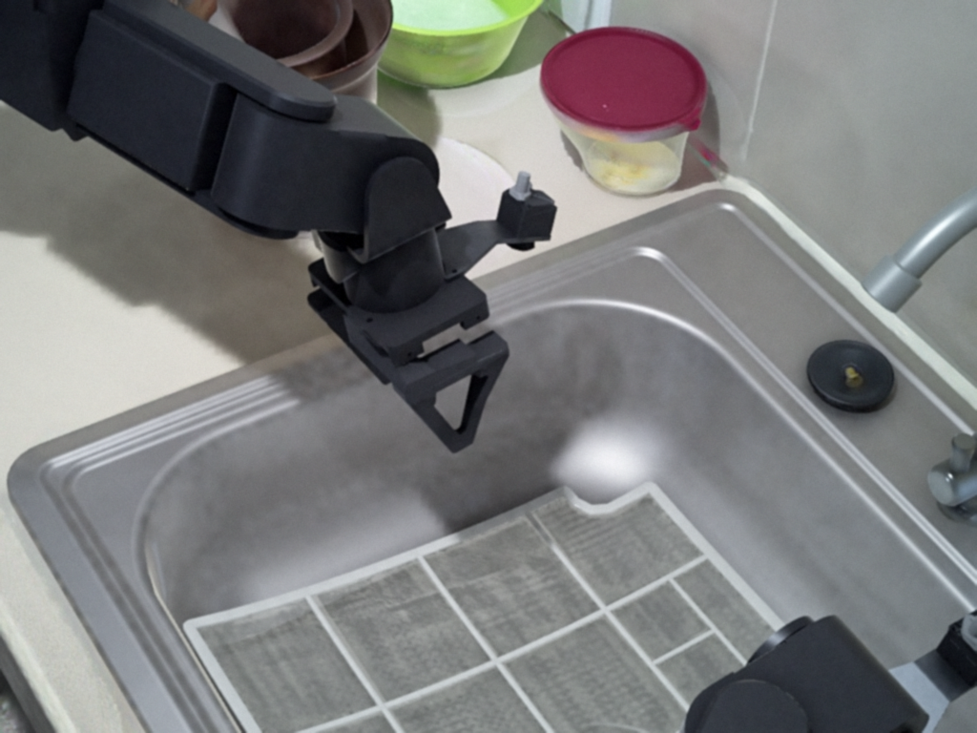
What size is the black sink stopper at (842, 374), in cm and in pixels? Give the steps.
Actual size ≈ 5.7 cm
Edges: (806, 374), (893, 374)
Apparent size = 893 − 806 = 87 px
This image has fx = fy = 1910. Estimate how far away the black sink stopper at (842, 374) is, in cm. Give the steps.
Distance = focal length × actual size ÷ apparent size = 1910 × 5.7 ÷ 87 = 125.1 cm
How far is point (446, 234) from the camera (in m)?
1.11
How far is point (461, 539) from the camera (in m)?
1.28
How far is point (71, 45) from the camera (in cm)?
103.4
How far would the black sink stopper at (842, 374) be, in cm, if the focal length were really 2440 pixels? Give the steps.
Distance = focal length × actual size ÷ apparent size = 2440 × 5.7 ÷ 87 = 159.9 cm
